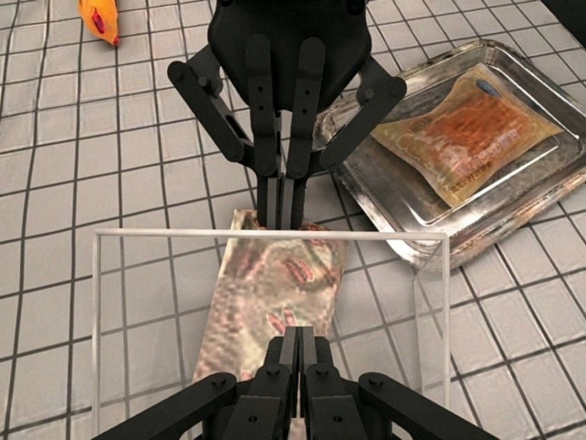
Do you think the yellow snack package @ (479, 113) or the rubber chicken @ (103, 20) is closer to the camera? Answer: yellow snack package
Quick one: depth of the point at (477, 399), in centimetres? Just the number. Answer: 21.9
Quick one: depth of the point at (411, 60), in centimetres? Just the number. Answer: 36.0
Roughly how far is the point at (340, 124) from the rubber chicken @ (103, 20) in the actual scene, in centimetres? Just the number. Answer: 27.6
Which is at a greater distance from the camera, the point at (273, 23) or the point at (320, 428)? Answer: point at (273, 23)
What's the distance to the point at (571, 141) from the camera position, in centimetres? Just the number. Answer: 30.4
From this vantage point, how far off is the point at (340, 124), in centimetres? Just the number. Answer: 31.2
